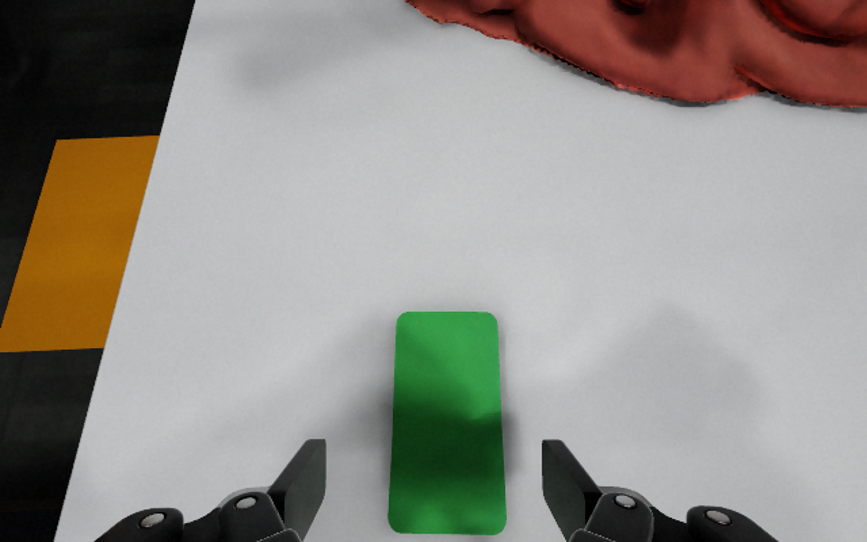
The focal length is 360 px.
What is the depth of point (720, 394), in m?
0.20
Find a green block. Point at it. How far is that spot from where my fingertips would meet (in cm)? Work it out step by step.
Where the fingertips would meet: pixel (434, 453), depth ≈ 14.3 cm
Green block: pixel (453, 458), depth ≈ 17.2 cm
Forward = object depth − fingertip depth = 17.2 − 14.3 = 2.9 cm
Right of the fingertips ≈ 0.9 cm
Down from the fingertips ≈ 1.7 cm
Total distance = √(forward² + right² + down²) = √(2.9² + 0.9² + 1.7²) = 3.5 cm
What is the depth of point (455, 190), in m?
0.23
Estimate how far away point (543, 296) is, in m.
0.21
